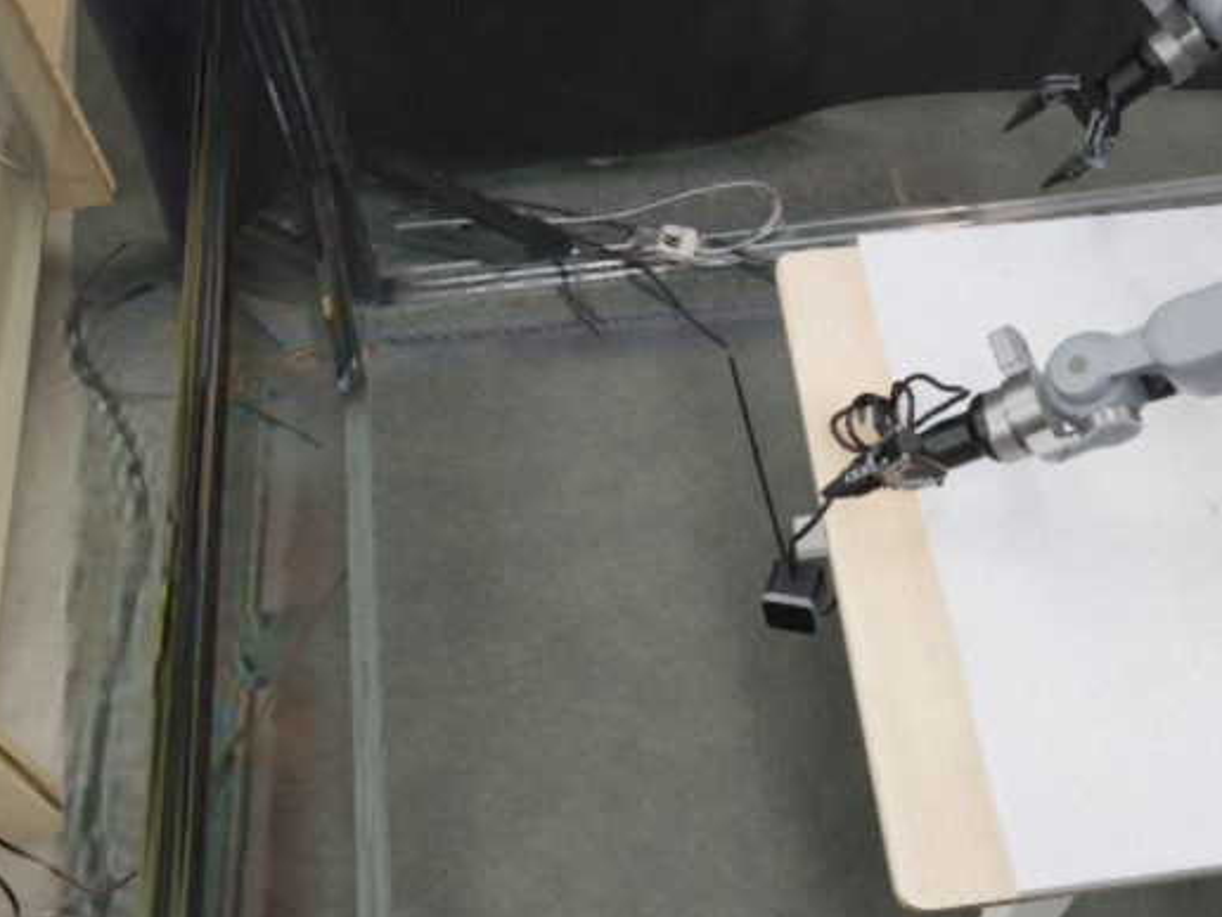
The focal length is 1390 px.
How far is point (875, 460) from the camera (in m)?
1.381
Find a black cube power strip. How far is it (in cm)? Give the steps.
Pixel: (787, 607)
Edges: (786, 630), (803, 563)
Apparent size = sqrt((803 - 786)**2 + (630 - 563)**2) = 69 px
Real size ~ 7.8 cm
Distance = focal length * real size / apparent size = 1390 * 7.8 / 69 = 157.1 cm
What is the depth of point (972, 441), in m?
1.334
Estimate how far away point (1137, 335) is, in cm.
124.9
